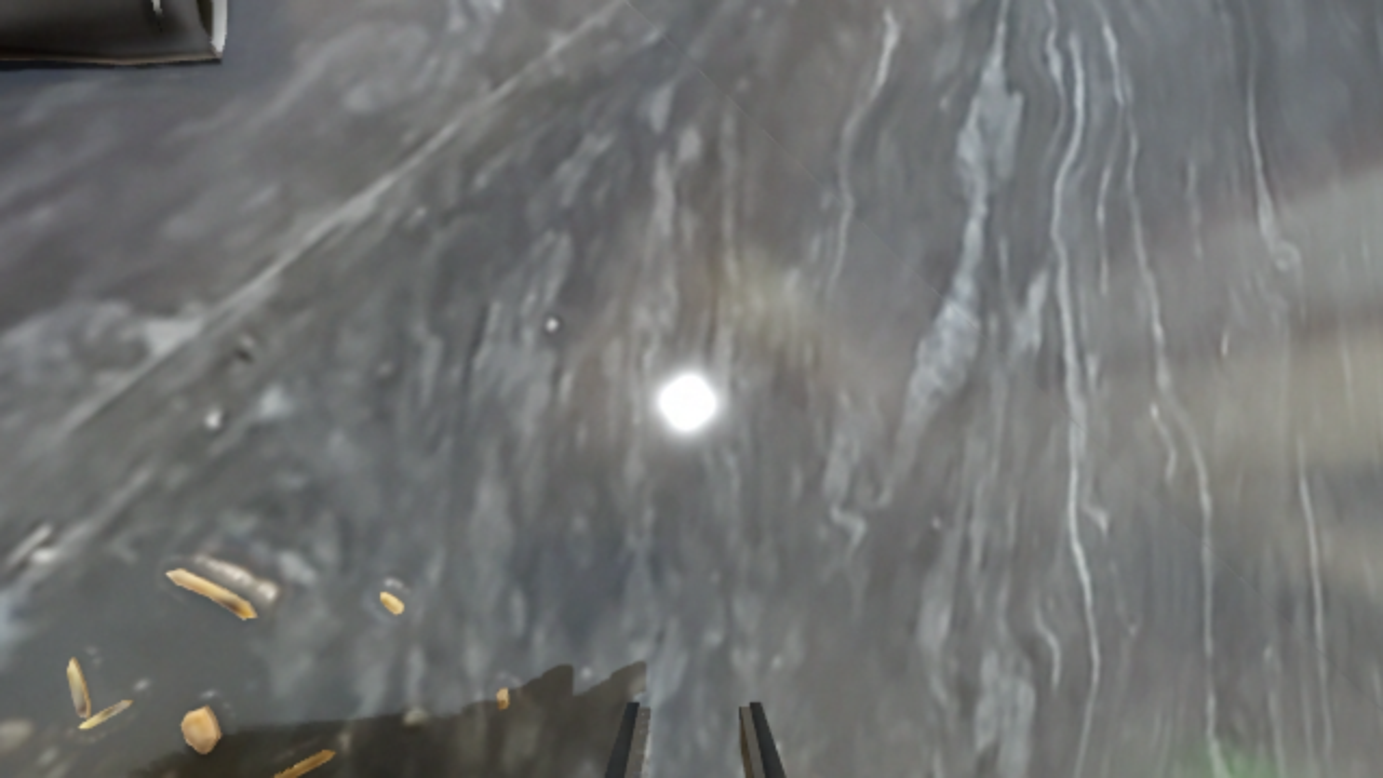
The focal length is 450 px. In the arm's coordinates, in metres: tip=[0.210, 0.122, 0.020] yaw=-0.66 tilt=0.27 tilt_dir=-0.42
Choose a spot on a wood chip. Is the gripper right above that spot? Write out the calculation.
Wood chip: pixel (247, 612)
Where the gripper would land: (650, 635)
Gap right in the image ≈ -0.154 m
Gap up in the image ≈ 0.024 m
Image right, in the arm's axes = (cos(yaw), sin(yaw)) = (cos(-0.66), sin(-0.66)) = (0.790, -0.613)
Image up, in the arm's axes = (-sin(yaw), cos(yaw)) = (0.613, 0.790)
Move = gap right × image right + gap up × image up = -0.154 × (0.790, -0.613) + 0.024 × (0.613, 0.790) = (-0.107, 0.113) m
Target = tip + move = (0.210, 0.122) + (-0.107, 0.113) = (0.103, 0.235) m
Distance to move = √((-0.107)² + 0.113²) = 0.156 m
Lined up (within 0.02 m)? 0.156 ≥ 0.02, so no
